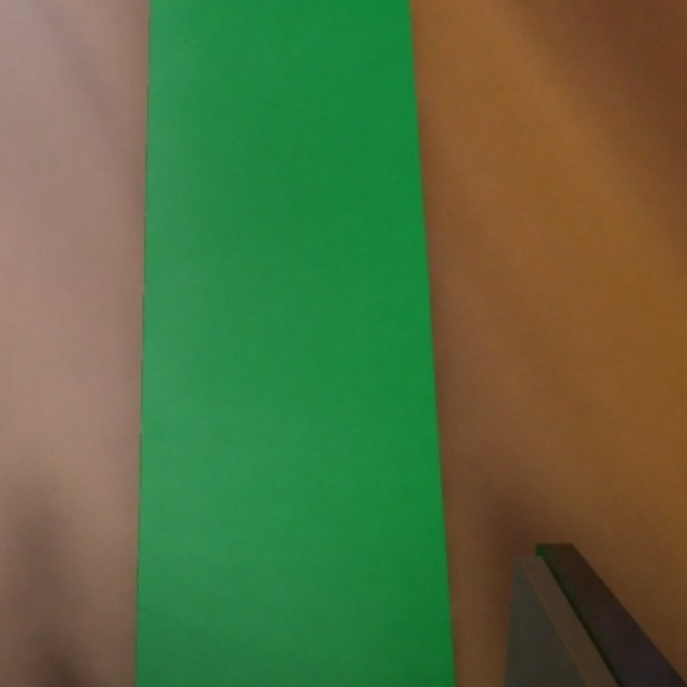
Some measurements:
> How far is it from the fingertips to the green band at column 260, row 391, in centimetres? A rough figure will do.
4 cm
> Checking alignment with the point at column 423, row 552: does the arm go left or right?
right
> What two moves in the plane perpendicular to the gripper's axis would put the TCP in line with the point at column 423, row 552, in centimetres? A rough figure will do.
right 3 cm, down 1 cm
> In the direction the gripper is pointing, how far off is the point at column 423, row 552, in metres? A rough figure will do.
0.02 m
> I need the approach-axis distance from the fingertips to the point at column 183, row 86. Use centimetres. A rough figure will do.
6 cm
